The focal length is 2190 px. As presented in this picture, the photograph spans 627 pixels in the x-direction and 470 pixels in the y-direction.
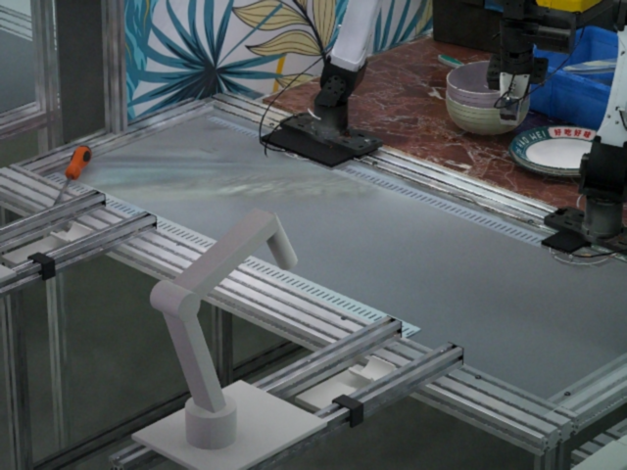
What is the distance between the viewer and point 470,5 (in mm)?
4385

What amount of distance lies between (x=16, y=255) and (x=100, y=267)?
166.1cm

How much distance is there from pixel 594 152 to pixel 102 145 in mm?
923

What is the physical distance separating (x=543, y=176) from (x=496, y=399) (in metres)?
0.79

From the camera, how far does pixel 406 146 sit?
156.79 inches

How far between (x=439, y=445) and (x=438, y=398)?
52.60 inches

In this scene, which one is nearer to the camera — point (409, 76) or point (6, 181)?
point (6, 181)

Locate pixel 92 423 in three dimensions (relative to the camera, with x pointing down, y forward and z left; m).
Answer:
(0.394, 4.579, 0.461)

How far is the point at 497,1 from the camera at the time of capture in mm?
3758

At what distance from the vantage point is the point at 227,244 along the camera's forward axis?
2882 millimetres

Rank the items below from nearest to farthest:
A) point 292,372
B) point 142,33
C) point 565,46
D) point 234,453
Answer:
point 234,453 < point 292,372 < point 565,46 < point 142,33

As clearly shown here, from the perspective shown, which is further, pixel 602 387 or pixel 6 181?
pixel 6 181

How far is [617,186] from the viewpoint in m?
3.57

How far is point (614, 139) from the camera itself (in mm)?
3563

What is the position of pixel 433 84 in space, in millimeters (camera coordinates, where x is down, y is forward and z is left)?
(-292, 4255, -233)

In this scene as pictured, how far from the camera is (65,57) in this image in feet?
13.47

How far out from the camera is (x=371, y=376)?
3205mm
